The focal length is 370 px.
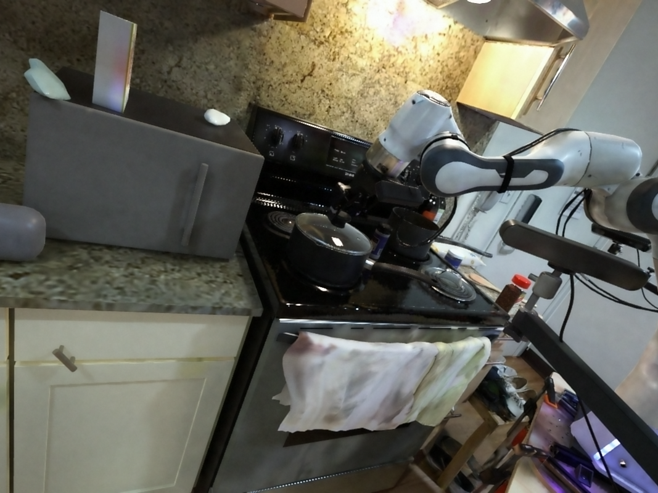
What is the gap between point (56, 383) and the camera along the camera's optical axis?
2.440 ft

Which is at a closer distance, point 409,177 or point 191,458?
point 191,458

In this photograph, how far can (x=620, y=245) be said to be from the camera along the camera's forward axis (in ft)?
4.013

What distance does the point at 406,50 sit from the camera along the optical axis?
1.257 metres

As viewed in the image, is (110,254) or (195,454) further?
(195,454)

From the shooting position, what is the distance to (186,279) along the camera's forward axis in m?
0.810

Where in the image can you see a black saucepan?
[324,260]

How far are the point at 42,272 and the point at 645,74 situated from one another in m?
2.470

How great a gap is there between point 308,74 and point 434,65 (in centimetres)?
48.0

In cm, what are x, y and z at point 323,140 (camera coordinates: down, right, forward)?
(-35.4, -1.9, 122.3)

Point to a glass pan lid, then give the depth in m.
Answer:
(354, 244), 0.867 m

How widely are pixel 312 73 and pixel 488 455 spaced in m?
1.933

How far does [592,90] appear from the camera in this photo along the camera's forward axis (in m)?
1.685

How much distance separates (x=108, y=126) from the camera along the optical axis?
69.5cm

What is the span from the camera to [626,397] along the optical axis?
0.820m

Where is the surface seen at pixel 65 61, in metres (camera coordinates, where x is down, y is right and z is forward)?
(-0.478, -0.682, 0.939)

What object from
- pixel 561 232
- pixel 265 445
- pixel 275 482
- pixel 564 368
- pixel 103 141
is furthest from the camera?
pixel 561 232

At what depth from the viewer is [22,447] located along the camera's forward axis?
79.4 centimetres

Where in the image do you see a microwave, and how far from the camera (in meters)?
(157, 203), 0.798 meters

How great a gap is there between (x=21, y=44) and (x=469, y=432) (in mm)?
2345

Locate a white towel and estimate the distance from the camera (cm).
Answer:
(312,389), 84.1 cm
